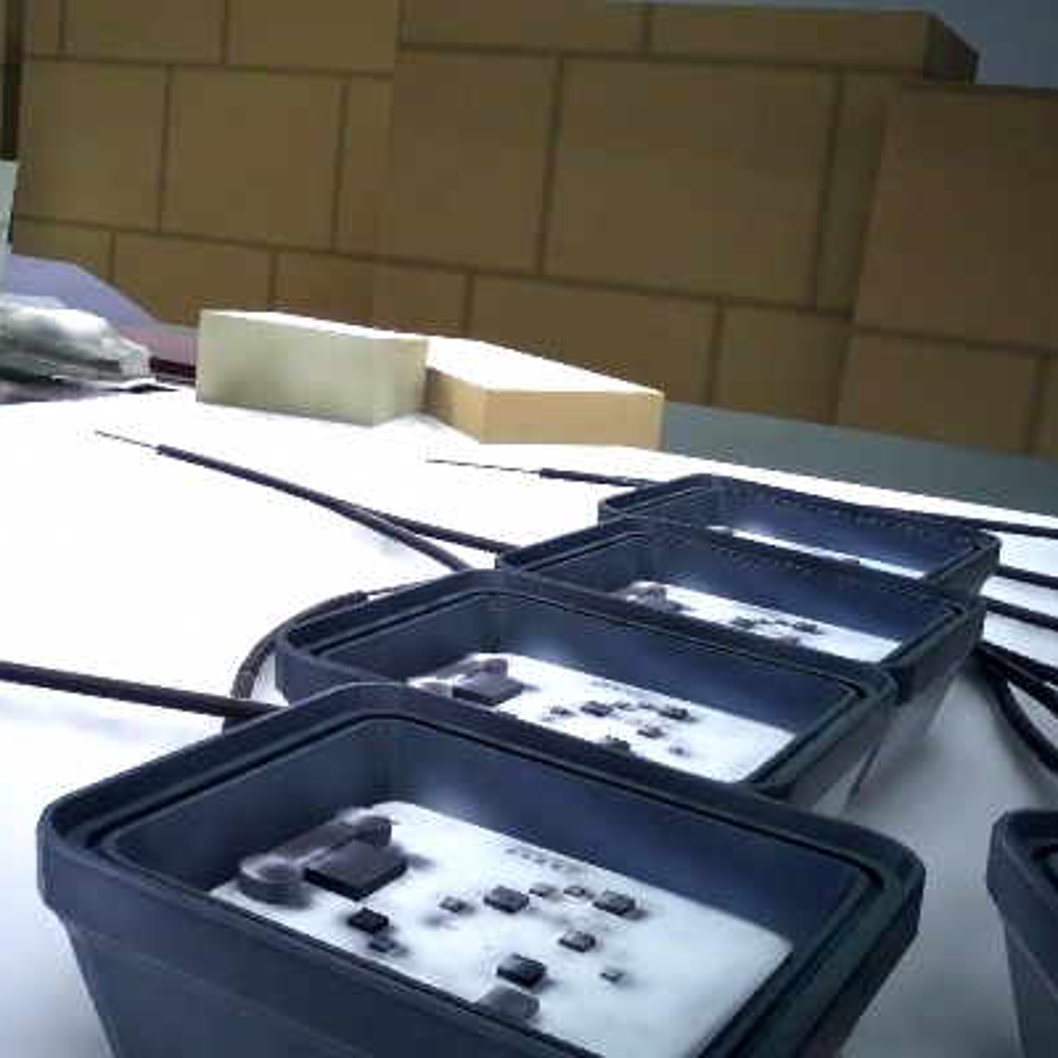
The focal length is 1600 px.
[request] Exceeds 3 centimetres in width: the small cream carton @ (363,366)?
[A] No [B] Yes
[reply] [B] Yes
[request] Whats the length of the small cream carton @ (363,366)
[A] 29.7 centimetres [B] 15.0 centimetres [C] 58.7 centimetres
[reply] [B] 15.0 centimetres
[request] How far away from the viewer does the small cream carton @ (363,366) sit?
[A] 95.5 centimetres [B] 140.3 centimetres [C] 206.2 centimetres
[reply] [A] 95.5 centimetres
